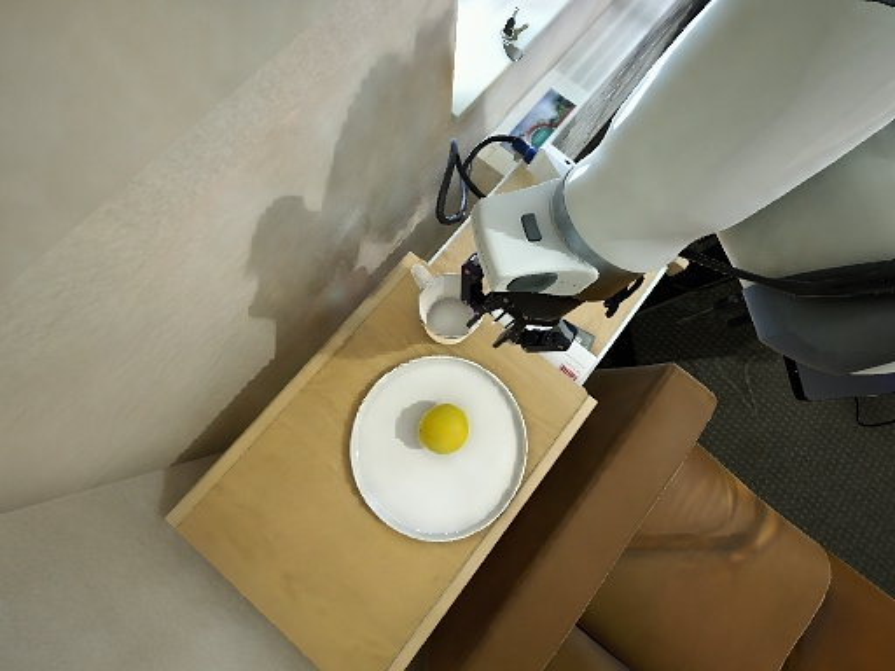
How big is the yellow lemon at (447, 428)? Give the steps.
Physical size ≈ 7.1 cm
Edges: (418, 428), (468, 428)
Size in the image = 468 - 418 = 50 px
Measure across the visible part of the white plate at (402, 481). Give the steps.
Physical size ≈ 27.2 cm
Edges: (438, 356), (438, 541)
Size in the image = 541 - 356 = 185 px
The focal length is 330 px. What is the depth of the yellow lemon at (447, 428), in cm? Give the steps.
Depth = focal length · physical size / size in the image = 330 · 7.1 / 50 = 46.9 cm
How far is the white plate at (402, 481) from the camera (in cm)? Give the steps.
Depth = focal length · physical size / size in the image = 330 · 27.2 / 185 = 48.5 cm
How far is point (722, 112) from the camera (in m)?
0.129
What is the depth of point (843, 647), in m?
0.743
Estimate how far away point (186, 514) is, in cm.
49.2
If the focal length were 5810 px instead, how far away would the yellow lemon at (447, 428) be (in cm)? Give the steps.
Depth = focal length · physical size / size in the image = 5810 · 7.1 / 50 = 825.0 cm
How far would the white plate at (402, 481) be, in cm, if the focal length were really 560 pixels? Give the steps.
Depth = focal length · physical size / size in the image = 560 · 27.2 / 185 = 82.3 cm
